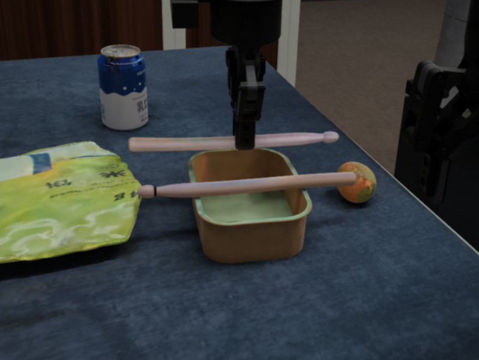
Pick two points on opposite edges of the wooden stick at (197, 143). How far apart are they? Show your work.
Physical size ≈ 11.8 cm
Opposite edges: (128, 144), (235, 143)
Size in pixels = √((235 - 128)² + (144 - 143)²) = 107 px
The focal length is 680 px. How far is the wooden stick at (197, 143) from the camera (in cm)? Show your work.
Depth = focal length × physical size / size in pixels = 680 × 11.8 / 107 = 75.0 cm
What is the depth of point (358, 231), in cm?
77.2
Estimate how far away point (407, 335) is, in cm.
61.9
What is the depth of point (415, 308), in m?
0.65
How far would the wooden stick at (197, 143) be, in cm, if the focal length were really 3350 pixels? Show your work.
Depth = focal length × physical size / size in pixels = 3350 × 11.8 / 107 = 369.4 cm
